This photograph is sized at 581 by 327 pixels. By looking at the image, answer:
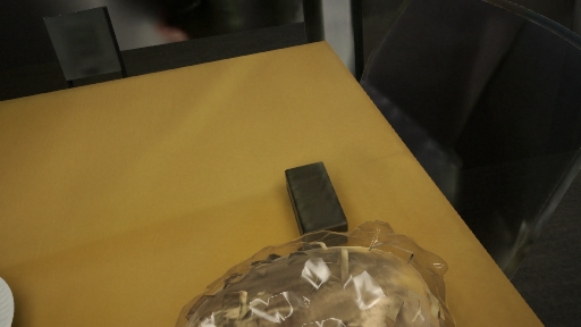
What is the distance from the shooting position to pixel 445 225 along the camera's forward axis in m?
0.60

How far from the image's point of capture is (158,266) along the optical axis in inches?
23.63

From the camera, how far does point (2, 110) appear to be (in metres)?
0.99

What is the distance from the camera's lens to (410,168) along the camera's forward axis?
0.70 meters

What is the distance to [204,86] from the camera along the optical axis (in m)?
0.98

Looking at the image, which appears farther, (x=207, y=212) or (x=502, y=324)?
(x=207, y=212)

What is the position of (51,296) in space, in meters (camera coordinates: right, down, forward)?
(-0.260, 0.145, 0.579)

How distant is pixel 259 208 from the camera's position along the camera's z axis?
0.67 m

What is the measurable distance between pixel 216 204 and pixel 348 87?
352 mm

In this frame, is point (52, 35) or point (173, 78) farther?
point (52, 35)

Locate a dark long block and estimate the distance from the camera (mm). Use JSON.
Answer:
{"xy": [318, 187], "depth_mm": 639}

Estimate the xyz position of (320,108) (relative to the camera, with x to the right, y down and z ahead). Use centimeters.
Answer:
(4.9, -8.9, 86.2)

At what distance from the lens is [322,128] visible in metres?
0.81

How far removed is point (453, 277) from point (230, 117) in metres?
0.46

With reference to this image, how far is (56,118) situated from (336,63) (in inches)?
20.25

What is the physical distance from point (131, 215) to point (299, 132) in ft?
0.90

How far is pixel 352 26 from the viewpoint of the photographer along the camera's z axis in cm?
169.6

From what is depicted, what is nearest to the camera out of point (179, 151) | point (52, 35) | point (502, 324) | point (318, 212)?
point (502, 324)
